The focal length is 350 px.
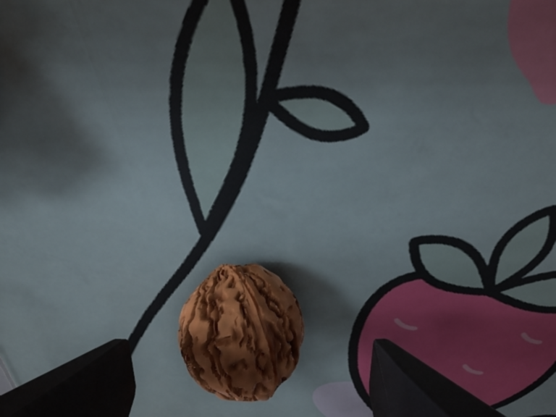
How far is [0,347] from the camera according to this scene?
0.110 m

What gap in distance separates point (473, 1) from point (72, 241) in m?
0.106

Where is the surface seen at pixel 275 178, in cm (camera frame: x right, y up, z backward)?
(-0.1, 0.7, -8.4)

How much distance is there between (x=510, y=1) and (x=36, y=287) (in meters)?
0.131

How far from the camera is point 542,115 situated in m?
0.078

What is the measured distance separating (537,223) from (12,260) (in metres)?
0.137

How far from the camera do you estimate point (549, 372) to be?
11.4cm

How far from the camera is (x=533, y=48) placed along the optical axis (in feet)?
0.235

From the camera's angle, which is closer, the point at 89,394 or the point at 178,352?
the point at 89,394

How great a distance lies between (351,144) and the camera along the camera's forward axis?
0.080m

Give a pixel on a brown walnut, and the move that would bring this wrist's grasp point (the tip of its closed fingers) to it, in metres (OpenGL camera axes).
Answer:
(224, 328), offset (-0.005, 0.008, 0.003)

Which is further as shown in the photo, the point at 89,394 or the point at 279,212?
the point at 279,212

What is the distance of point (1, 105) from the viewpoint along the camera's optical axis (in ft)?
0.251

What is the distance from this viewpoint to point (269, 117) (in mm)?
78

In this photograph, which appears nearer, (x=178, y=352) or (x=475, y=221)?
(x=475, y=221)

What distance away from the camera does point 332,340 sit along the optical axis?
0.108 meters

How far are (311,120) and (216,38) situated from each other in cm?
2.6

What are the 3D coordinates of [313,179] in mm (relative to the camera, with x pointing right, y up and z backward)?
(8, 7, -84)
